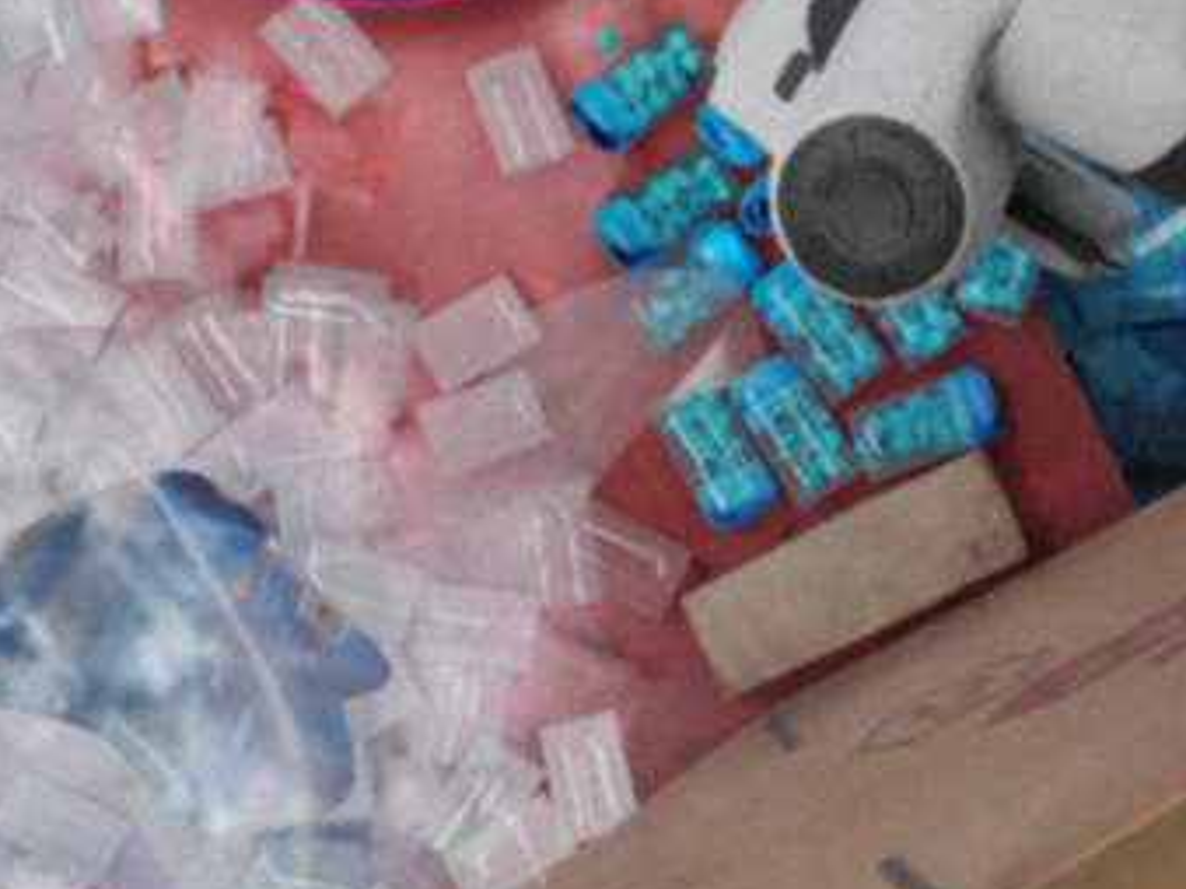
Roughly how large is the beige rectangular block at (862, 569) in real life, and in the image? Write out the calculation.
Physical span ≈ 15.6 cm
Endpoints: (703, 649), (1007, 498)
Apparent span = √((1007 - 703)² + (649 - 498)²) = 339 px
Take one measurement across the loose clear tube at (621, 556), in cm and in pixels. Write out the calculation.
Physical span ≈ 4.9 cm
Endpoints: (584, 537), (678, 587)
Apparent span = √((678 - 584)² + (587 - 537)²) = 106 px
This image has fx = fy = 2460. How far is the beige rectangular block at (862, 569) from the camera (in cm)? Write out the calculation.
Distance = focal length · physical span / apparent span = 2460 · 15.6 / 339 = 113.2 cm
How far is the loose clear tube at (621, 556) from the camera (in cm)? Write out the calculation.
Distance = focal length · physical span / apparent span = 2460 · 4.9 / 106 = 113.7 cm
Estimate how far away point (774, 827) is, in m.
0.90
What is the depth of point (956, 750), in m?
0.87
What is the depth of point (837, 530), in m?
1.14
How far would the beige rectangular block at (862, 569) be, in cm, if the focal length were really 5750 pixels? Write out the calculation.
Distance = focal length · physical span / apparent span = 5750 · 15.6 / 339 = 264.6 cm
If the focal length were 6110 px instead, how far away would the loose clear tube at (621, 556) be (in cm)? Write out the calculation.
Distance = focal length · physical span / apparent span = 6110 · 4.9 / 106 = 282.4 cm
